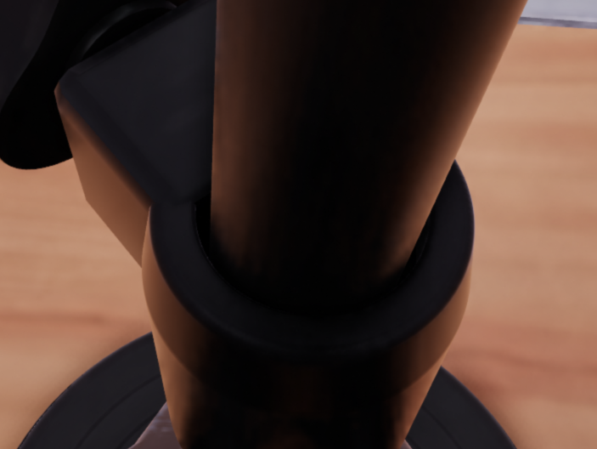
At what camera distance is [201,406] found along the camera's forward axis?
0.06 m

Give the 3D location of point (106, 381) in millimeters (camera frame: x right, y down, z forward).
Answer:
(-39, 32, 186)

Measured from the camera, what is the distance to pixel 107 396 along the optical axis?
0.605ft

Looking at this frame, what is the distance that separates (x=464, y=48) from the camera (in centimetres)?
3.3

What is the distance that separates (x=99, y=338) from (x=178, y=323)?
16.6 centimetres

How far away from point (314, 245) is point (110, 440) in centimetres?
14.6

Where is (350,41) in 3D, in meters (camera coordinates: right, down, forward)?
(0.002, -0.006, 0.032)

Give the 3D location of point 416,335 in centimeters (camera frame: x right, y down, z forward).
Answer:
(0.7, 0.6, 5.1)

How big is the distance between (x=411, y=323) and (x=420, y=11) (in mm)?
24

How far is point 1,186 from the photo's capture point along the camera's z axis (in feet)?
0.76

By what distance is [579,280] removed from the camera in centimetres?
22.2

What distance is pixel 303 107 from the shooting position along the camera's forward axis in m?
0.04

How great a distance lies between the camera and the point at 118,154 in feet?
0.18

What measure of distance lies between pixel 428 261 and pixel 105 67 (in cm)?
2.3

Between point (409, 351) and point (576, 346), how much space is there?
173 mm

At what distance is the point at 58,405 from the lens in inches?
7.24

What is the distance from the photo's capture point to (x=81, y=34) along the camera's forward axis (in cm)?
6.3

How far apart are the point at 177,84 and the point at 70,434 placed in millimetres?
137
